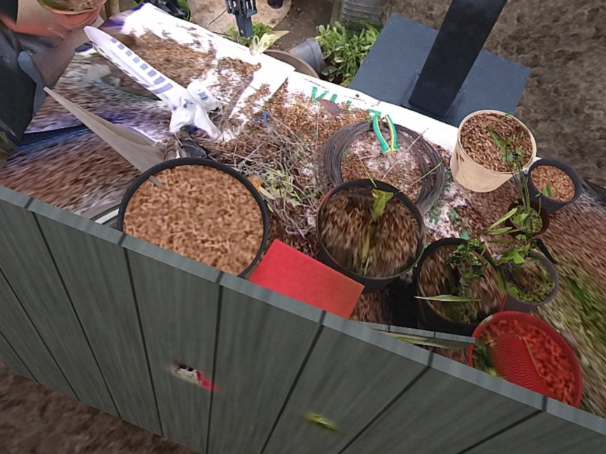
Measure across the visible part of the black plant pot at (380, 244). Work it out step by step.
True size ≈ 24.3 cm
Edges: (324, 196), (412, 267)
Size in pixels = √((412 - 324)² + (267 - 196)²) = 113 px
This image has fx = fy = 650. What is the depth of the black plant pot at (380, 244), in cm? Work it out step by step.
Depth = focal length · true size / size in pixels = 650 · 24.3 / 113 = 139.8 cm
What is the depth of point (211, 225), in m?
1.31
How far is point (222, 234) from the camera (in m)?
1.30
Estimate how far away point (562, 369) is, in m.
1.31
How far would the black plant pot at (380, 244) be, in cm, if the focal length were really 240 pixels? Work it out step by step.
Depth = focal length · true size / size in pixels = 240 · 24.3 / 113 = 51.6 cm
